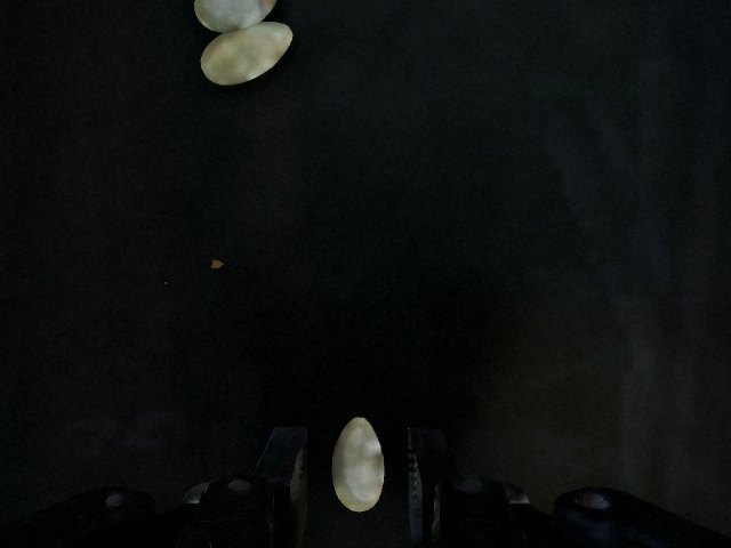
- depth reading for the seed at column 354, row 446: 16.2cm
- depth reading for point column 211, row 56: 15.7cm
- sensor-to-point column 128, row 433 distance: 16.5cm
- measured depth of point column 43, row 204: 16.2cm
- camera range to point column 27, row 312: 16.3cm
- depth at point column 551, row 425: 16.5cm
